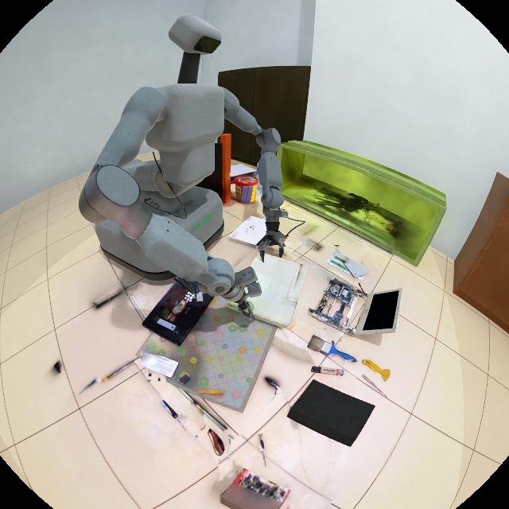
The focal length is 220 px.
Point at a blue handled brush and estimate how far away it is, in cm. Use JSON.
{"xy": [320, 347], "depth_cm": 74.0}
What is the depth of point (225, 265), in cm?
58.0
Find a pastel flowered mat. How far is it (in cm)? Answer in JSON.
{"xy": [226, 339], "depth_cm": 76.2}
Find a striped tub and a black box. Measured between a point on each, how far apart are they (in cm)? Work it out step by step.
Striped tub: pixel (246, 184), depth ≈ 147.4 cm
Black box: pixel (315, 404), depth ≈ 55.5 cm
Difference in the image plane ≈ 96.6 cm
Depth difference = 147.4 − 55.5 = 91.9 cm
Total distance = √(difference in the image plane² + depth difference²) = √(96.6² + 91.9²) = 133.3 cm
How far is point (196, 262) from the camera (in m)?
0.49
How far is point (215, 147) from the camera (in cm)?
127.7
